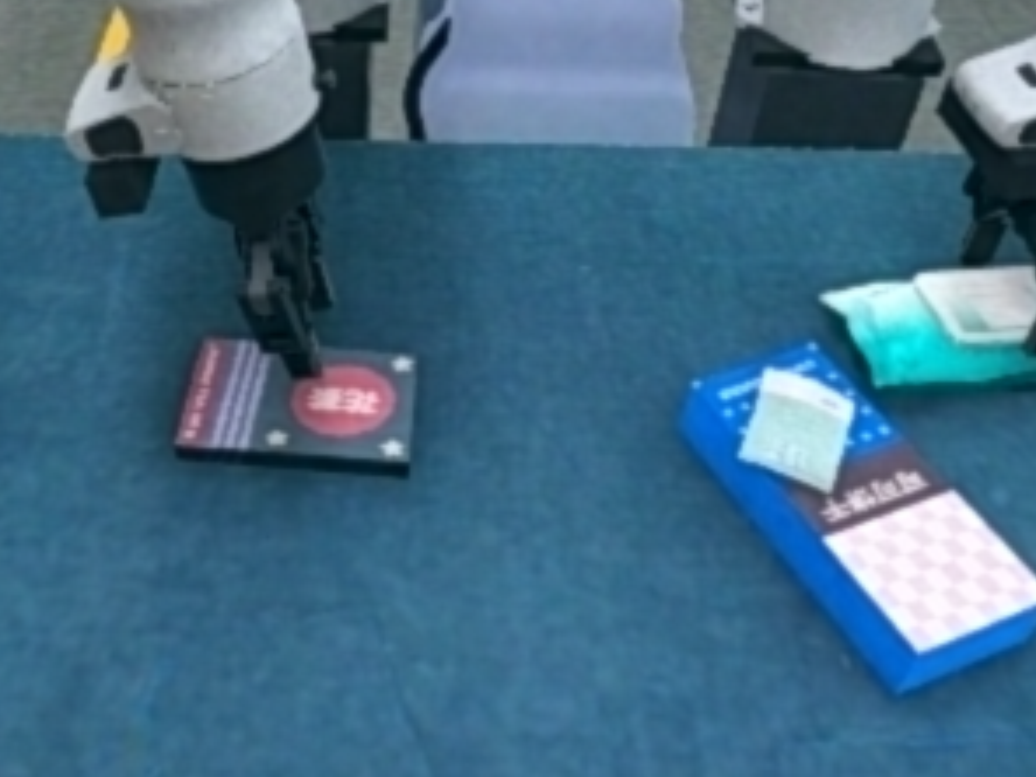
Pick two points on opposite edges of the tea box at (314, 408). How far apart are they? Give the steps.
True span ≈ 14.4 cm
Endpoints: (189, 398), (412, 416)
Span in pixels = √((412 - 189)² + (416 - 398)²) = 224 px
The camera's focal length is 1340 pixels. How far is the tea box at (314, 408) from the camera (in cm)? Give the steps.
Depth = focal length × true span / span in pixels = 1340 × 14.4 / 224 = 86.1 cm
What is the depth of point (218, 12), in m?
0.626
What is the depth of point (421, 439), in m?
0.867
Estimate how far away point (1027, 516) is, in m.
0.840
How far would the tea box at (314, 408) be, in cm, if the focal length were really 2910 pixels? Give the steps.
Depth = focal length × true span / span in pixels = 2910 × 14.4 / 224 = 187.1 cm
